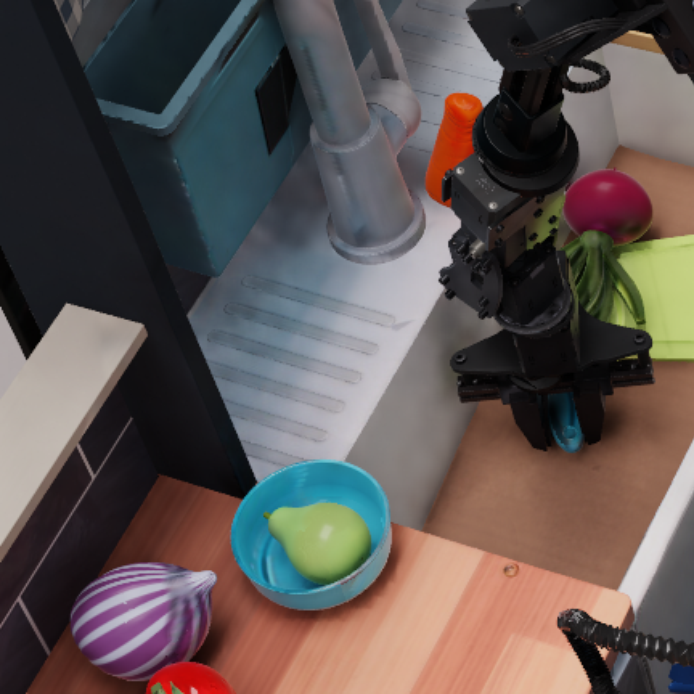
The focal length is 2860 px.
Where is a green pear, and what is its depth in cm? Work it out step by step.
Pixel: (344, 535)
Edges: (287, 557), (353, 510)
Span in pixels = √((353 − 287)² + (557 − 510)²) = 81 px
Actual span ≈ 3.6 cm
Distance from the camera = focal length × actual span / span in pixels = 2860 × 3.6 / 81 = 127.1 cm
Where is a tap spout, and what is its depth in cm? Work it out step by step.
Pixel: (349, 113)
Edges: (297, 76), (351, 58)
Span in pixels = √((351 − 297)² + (76 − 58)²) = 57 px
Actual span ≈ 2.7 cm
Distance from the camera = focal length × actual span / span in pixels = 2860 × 2.7 / 57 = 135.5 cm
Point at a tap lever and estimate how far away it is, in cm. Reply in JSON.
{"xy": [404, 105], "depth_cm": 140.8}
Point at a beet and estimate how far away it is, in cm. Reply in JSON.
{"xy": [619, 216], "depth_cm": 150.4}
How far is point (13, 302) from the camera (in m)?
1.298
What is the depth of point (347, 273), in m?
1.421
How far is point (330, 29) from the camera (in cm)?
132.4
